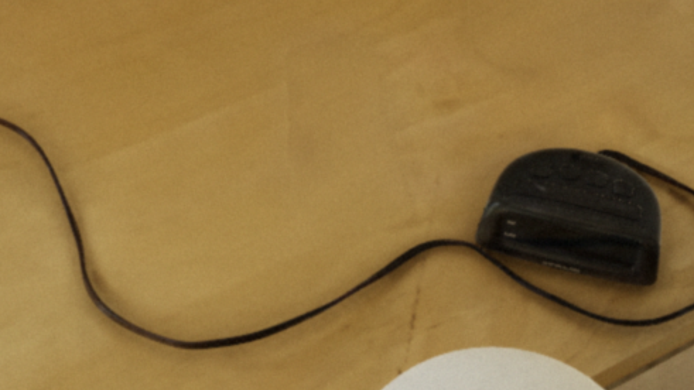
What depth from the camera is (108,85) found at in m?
0.760

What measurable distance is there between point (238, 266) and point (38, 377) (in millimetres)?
123

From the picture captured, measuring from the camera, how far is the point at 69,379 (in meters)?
0.637

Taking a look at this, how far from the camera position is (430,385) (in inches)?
13.16

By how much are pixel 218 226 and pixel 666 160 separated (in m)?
0.272

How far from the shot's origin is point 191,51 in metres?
0.776

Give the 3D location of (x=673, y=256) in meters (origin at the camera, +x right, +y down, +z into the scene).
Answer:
(0.186, 0.035, 0.675)

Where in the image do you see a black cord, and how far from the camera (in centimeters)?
(679, 312), 63.5 centimeters

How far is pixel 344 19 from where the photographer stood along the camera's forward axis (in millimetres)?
792

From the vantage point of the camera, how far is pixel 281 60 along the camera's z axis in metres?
0.770

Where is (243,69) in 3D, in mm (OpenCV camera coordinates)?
(-67, -81, 766)

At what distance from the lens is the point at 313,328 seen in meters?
0.652

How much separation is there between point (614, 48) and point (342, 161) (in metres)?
0.200

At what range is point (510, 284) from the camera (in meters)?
0.666
